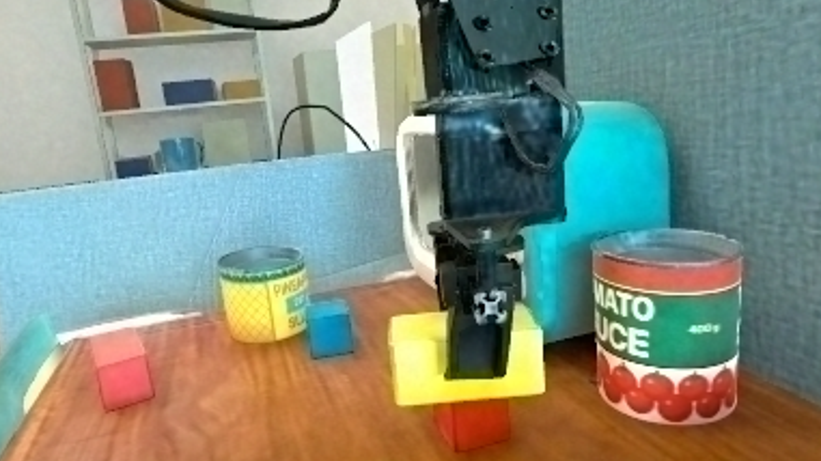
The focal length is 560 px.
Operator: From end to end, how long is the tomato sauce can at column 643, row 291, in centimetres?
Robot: 10.4 centimeters
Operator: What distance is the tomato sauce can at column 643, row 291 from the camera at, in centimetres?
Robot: 26.1 centimeters
